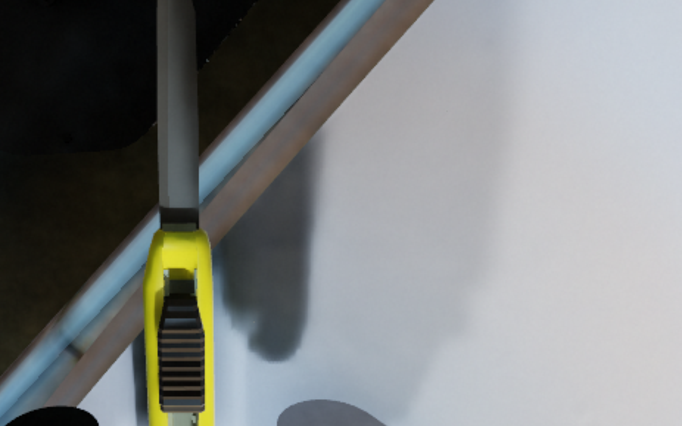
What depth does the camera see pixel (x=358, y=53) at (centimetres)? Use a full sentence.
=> The picture puts pixel (x=358, y=53) at a depth of 14.7cm.
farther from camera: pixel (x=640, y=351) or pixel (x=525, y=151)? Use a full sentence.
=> Seen from the camera, of pixel (x=640, y=351) and pixel (x=525, y=151) the further one is pixel (x=640, y=351).
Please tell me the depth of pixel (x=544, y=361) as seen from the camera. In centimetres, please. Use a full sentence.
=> The estimated depth of pixel (x=544, y=361) from the camera is 15.2cm.
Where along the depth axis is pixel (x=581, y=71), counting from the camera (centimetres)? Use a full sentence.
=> Measured from the camera, pixel (x=581, y=71) is 13.5cm away.
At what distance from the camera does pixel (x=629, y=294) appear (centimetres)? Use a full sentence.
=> In this image, the depth of pixel (x=629, y=294) is roughly 15.2cm.
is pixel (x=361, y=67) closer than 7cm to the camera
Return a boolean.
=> False
